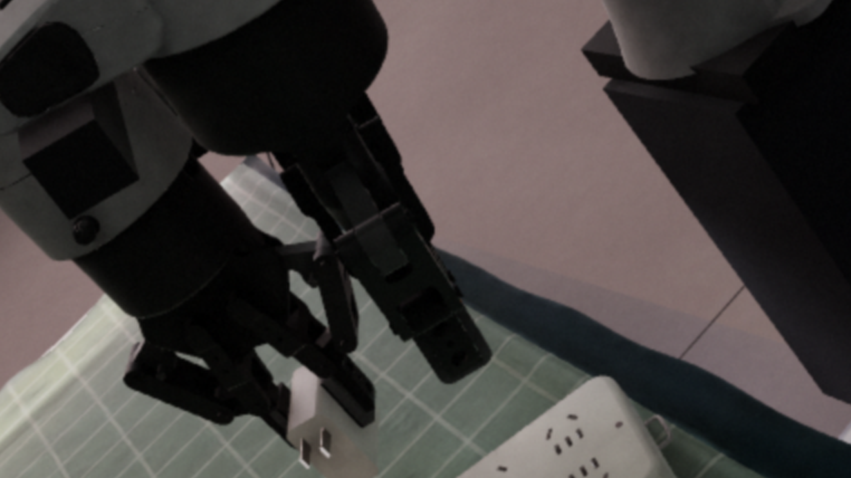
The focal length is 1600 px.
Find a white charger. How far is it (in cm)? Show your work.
Position in the image: (310, 419)
Edges: (289, 411), (378, 458)
Span in the image = sqrt((378 - 289)^2 + (458 - 411)^2) = 101 px
Real span: about 5.2 cm
Distance = focal length * real span / span in the image = 1600 * 5.2 / 101 = 82.4 cm
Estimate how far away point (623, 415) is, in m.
0.74
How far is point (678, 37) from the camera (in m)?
0.94
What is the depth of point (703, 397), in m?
0.77
